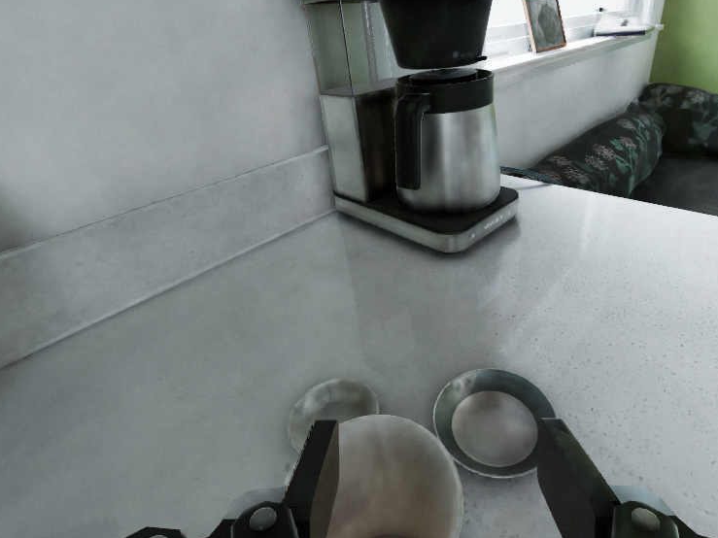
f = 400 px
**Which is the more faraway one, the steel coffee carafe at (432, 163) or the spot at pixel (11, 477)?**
The steel coffee carafe at (432, 163)

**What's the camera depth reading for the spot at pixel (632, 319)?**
Approx. 14.7 in

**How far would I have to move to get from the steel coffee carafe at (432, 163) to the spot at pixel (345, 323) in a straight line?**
Approx. 9.1 in

